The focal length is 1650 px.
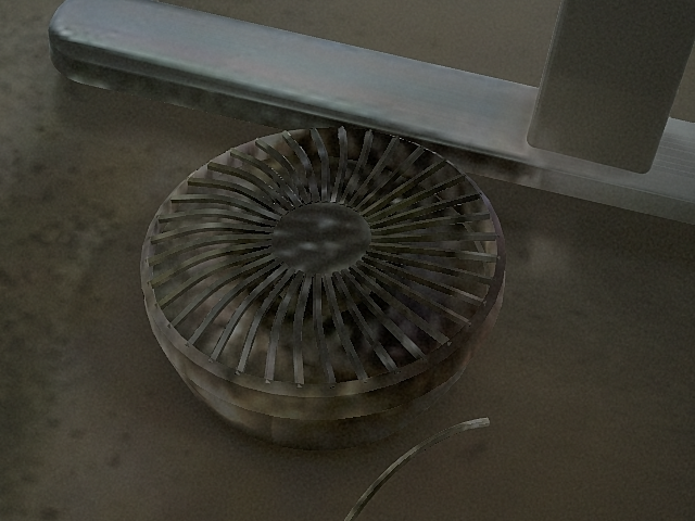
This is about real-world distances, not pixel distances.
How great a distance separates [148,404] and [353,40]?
34.5cm

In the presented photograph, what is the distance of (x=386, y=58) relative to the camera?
1081 mm

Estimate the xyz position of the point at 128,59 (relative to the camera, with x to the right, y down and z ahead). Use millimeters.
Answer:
(-140, -129, 1056)

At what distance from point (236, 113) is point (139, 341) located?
0.17 meters

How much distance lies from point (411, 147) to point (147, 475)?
9.91 inches

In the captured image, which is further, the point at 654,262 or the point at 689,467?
the point at 654,262

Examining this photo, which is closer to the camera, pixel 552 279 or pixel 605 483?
pixel 605 483

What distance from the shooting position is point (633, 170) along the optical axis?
103.1cm

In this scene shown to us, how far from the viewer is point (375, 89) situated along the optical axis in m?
1.06

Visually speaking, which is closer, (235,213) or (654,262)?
(235,213)

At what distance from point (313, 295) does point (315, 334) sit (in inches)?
1.05

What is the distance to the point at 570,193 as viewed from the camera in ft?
3.42

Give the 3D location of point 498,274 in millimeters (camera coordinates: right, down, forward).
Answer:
(84, 8, 922)

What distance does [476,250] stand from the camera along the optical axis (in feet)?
3.22

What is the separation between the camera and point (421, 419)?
0.96 metres

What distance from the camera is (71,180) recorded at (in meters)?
1.06

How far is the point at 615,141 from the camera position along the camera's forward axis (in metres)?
1.02
